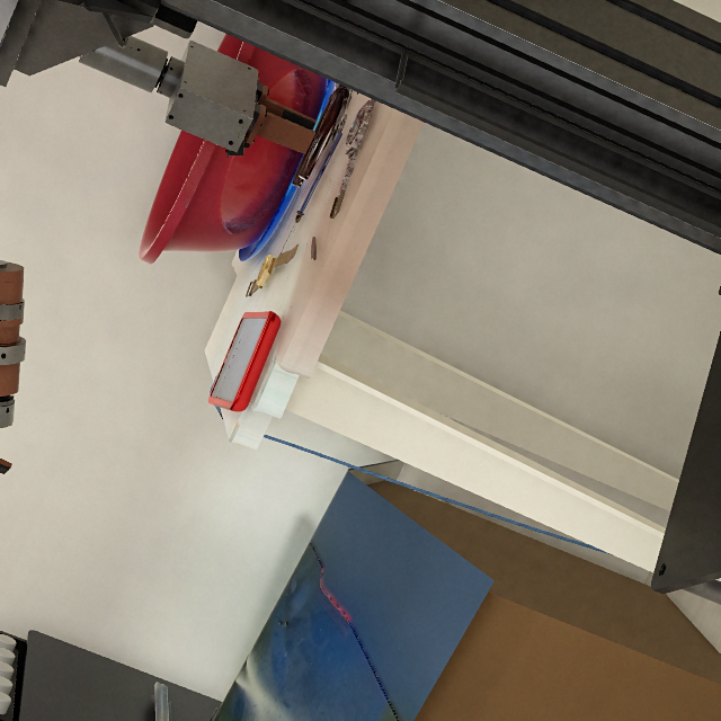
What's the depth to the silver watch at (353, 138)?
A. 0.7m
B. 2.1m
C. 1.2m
B
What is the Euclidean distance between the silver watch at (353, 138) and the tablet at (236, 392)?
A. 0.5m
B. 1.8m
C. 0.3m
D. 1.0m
C
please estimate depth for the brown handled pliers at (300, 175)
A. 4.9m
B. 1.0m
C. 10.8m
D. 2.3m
D
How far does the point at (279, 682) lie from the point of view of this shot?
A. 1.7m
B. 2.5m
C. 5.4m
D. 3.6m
B
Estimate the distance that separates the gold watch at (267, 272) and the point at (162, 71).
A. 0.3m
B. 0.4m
A
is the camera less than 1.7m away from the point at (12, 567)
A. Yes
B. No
B
